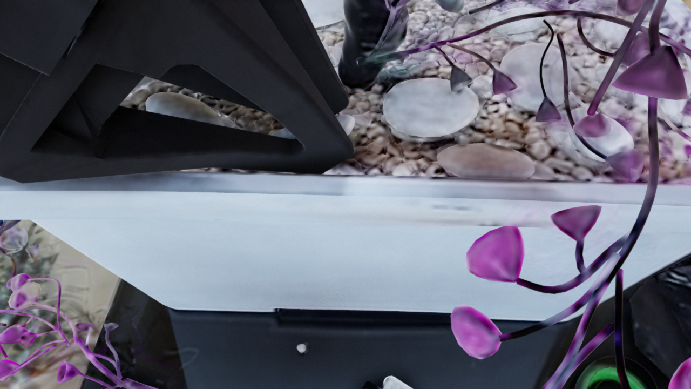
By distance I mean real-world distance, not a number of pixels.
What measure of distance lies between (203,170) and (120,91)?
0.051m

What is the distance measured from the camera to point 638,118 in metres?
0.148

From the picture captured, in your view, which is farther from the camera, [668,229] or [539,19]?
[539,19]

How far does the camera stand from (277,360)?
0.692 ft

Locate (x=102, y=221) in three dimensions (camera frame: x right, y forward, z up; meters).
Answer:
(-0.076, 0.138, -0.008)

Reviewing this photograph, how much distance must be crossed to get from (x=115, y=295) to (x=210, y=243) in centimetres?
11.4

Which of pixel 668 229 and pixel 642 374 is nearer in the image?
pixel 668 229

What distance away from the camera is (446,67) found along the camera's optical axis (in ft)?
0.541

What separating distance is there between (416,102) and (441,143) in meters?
0.016

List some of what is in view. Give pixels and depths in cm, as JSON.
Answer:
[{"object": "artificial purple flower tree", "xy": [379, 21], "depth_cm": 12.9}, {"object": "flower sprig", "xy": [29, 291], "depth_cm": 20.6}, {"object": "white pebble", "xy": [435, 99], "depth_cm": 14.1}]

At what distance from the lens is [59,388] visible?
0.204 meters

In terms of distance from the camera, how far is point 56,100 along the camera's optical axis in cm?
7.4

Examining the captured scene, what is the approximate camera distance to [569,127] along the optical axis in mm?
140

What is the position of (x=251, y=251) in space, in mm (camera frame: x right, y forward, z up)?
(-33, 157, -20)

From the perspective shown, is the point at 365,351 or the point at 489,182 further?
the point at 365,351

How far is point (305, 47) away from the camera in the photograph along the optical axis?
0.118 metres

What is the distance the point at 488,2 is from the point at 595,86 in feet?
0.217

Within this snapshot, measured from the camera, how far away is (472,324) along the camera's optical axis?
0.068 m
